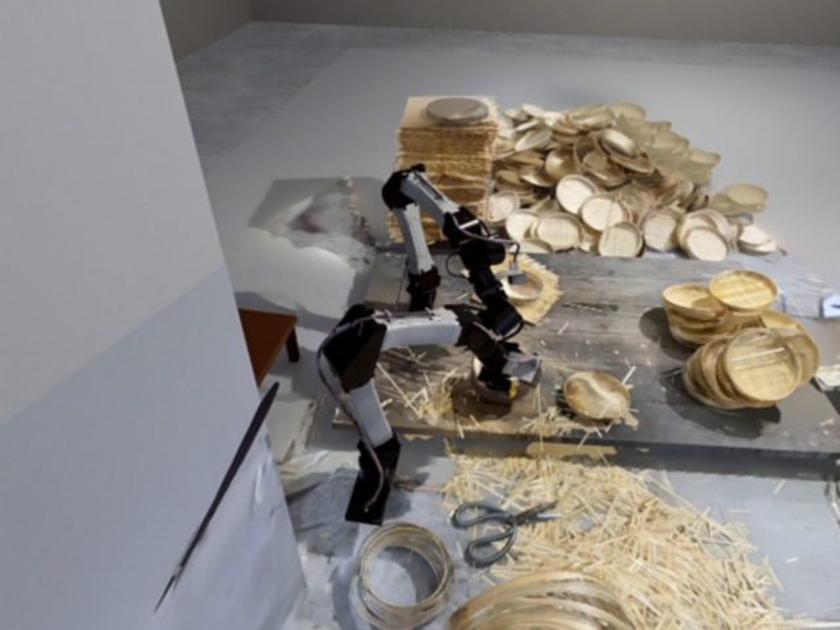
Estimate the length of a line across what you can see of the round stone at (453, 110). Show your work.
Physical size: about 20.1 cm
Opposite edges: (426, 110), (487, 110)
Size in pixels = 487 - 426 = 61 px
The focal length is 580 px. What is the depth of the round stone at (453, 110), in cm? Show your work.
Depth = focal length * physical size / size in pixels = 580 * 20.1 / 61 = 191.1 cm
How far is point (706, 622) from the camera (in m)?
1.12
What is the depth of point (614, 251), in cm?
211.1
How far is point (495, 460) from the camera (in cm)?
143.3
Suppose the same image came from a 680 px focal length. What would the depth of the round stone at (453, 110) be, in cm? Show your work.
Depth = focal length * physical size / size in pixels = 680 * 20.1 / 61 = 224.1 cm
